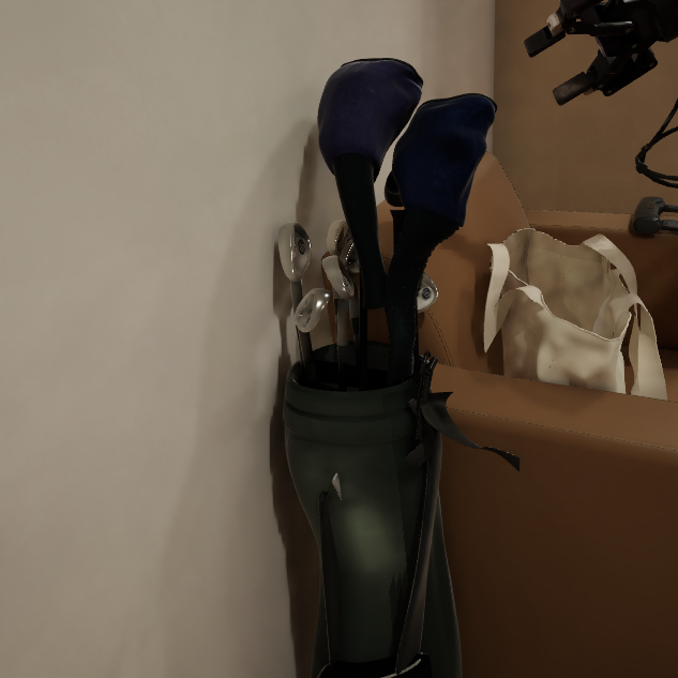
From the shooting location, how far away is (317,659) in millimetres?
887

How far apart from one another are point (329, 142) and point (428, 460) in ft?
1.236

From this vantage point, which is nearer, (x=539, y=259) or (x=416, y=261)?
(x=416, y=261)

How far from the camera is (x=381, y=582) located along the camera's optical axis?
801 mm

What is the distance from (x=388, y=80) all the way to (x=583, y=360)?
1.367 ft

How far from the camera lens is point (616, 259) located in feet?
2.976

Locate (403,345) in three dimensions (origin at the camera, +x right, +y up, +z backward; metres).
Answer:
(0.073, -0.007, -0.703)

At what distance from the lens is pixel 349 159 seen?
67.7cm

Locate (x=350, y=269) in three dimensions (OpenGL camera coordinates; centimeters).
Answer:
(1.5, 9.0, -80.7)

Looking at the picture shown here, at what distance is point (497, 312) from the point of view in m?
0.918

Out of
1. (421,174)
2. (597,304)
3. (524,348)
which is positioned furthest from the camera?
(597,304)

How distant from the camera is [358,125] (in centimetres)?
67.6

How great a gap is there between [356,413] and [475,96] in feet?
1.215

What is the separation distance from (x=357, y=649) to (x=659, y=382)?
0.543 m

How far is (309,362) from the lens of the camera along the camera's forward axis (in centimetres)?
75.6

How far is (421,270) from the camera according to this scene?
0.729 meters

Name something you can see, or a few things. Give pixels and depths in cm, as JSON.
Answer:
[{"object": "cream canvas tote bag", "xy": [602, 291], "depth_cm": 97.1}, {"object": "iron club", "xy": [295, 265], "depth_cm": 75.3}, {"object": "golf club head cover", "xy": [442, 179], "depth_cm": 66.9}]

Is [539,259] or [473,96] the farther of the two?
[539,259]
